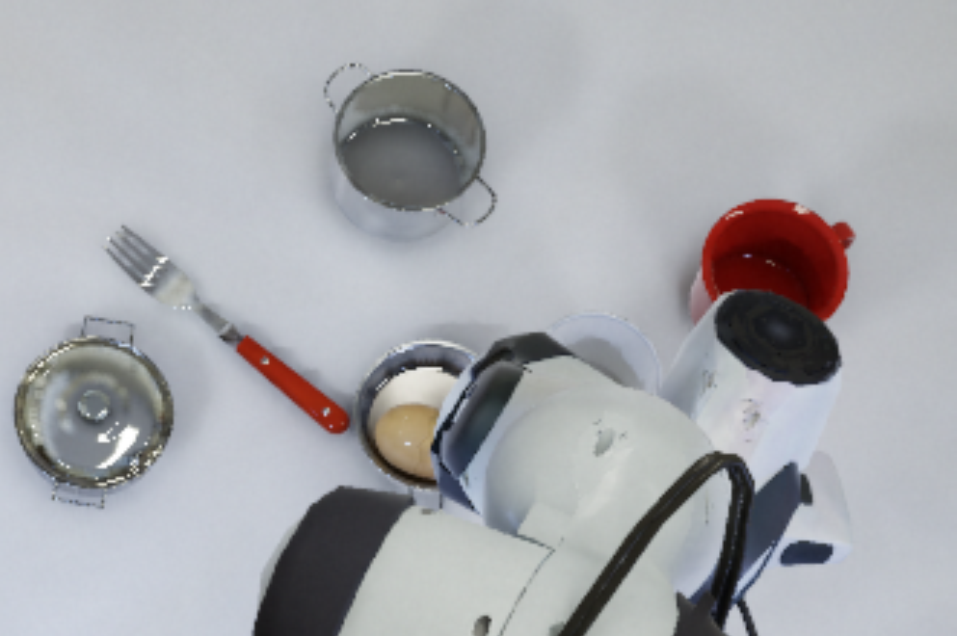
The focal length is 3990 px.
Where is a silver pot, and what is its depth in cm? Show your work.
Position in the image: (426, 122)
Edge pixels: (405, 70), (416, 239)
Size in the image = √((416 - 405)² + (239 - 70)²) = 169 px
True size ≈ 10.8 cm
Depth = focal length × true size / size in the image = 3990 × 10.8 / 169 = 255.0 cm
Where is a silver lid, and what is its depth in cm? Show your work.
Position in the image: (105, 414)
Edge pixels: (18, 411), (169, 411)
Size in the image = 169 - 18 = 151 px
True size ≈ 9.4 cm
Depth = focal length × true size / size in the image = 3990 × 9.4 / 151 = 248.4 cm
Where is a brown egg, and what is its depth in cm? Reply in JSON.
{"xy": [397, 440], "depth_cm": 247.6}
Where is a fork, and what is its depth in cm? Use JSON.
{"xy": [328, 411], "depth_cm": 251.0}
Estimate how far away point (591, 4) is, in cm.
262.2
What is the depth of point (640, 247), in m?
2.566
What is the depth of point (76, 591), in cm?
248.1
